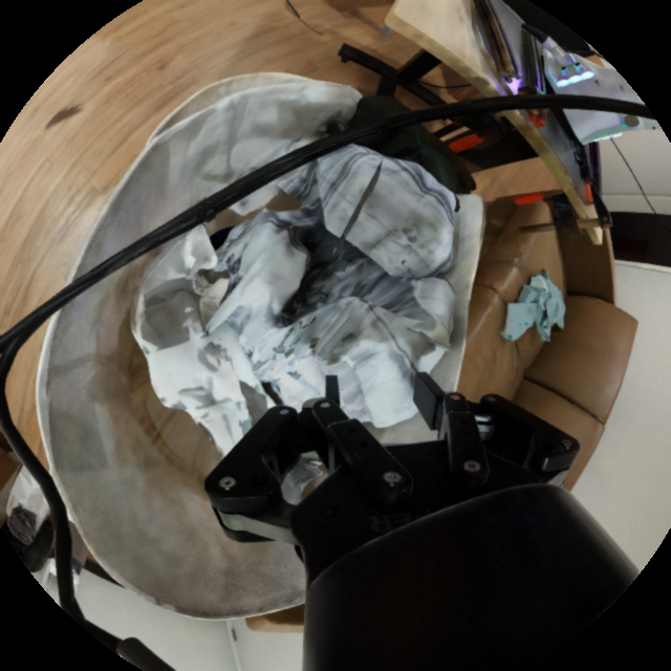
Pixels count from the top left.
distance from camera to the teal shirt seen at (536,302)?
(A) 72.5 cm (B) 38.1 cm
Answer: A
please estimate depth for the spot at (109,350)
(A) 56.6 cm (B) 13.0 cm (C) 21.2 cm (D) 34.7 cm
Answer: C
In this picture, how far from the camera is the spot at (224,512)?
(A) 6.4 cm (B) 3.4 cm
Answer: A
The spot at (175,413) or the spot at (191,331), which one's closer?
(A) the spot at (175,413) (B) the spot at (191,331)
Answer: B
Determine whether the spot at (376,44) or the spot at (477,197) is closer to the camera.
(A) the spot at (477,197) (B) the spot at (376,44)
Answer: A
